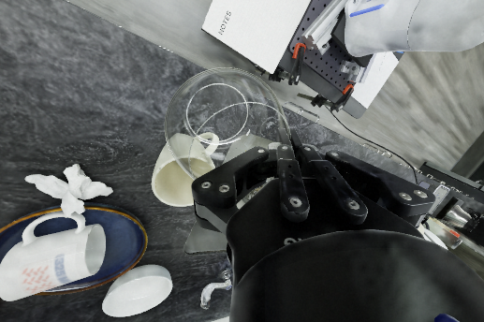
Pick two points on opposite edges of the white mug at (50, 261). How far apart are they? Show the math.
Actual span ≈ 10.9 cm
Edges: (36, 219), (58, 286)
Span in pixels = sqrt((58 - 36)^2 + (286 - 219)^2) = 71 px
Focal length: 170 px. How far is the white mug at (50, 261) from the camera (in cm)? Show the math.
Distance from the camera = focal length * actual span / span in pixels = 170 * 10.9 / 71 = 26.1 cm
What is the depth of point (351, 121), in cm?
186.2
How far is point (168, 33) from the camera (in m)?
0.955
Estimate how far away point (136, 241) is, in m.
0.385
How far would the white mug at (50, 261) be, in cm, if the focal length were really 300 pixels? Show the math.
Distance from the camera = focal length * actual span / span in pixels = 300 * 10.9 / 71 = 46.1 cm
